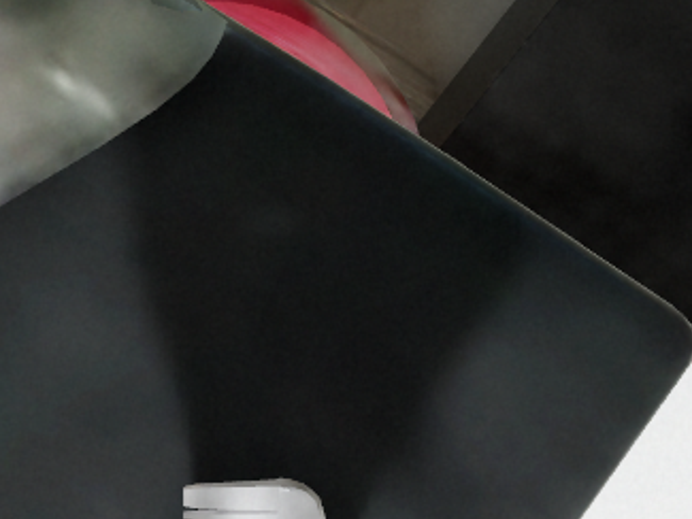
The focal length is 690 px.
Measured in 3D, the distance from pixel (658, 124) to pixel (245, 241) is 34.2 inches.
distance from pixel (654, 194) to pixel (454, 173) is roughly 33.5 inches
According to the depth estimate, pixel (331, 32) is 18.2 inches from the camera.
